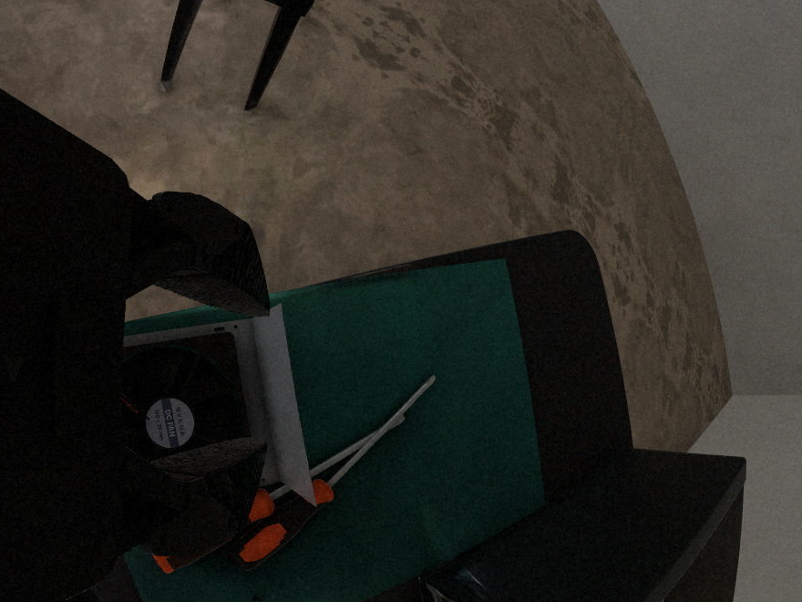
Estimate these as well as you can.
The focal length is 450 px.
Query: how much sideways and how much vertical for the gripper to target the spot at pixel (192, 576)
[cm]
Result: Left 12.4 cm and down 16.8 cm.
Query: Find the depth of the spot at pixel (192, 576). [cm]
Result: 32.5 cm.
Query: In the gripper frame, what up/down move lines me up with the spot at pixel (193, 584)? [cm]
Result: Down 17.6 cm.
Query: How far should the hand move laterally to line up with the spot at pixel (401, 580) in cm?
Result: Right 3.6 cm.
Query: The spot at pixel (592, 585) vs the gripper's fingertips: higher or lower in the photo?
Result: Lower.
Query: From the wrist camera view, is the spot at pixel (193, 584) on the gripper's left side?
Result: Yes.
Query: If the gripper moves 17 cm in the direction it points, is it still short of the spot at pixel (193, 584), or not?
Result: No.
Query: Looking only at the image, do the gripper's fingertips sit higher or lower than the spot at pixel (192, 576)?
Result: Higher.
